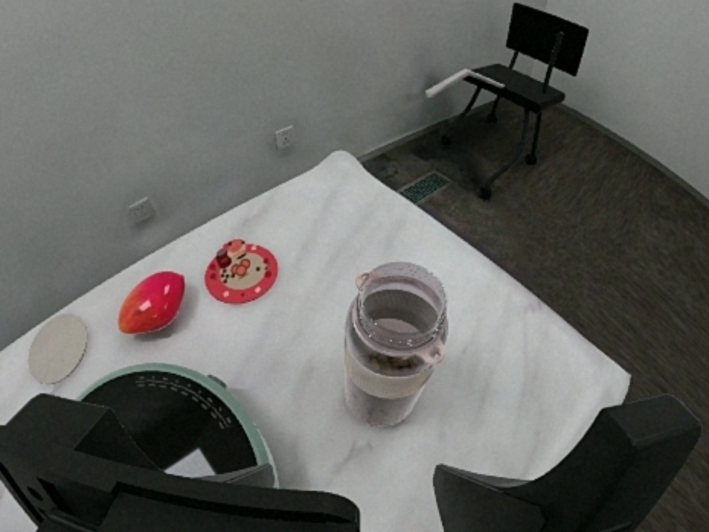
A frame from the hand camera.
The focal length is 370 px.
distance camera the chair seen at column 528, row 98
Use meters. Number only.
1.624
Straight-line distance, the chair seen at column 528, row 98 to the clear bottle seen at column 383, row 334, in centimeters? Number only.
187.3
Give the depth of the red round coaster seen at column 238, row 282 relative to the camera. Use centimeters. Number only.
50.4
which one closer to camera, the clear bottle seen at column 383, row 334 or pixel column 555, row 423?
clear bottle seen at column 383, row 334
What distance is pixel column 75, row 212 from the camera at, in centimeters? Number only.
101.2
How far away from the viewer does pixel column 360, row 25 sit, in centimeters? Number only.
136.9
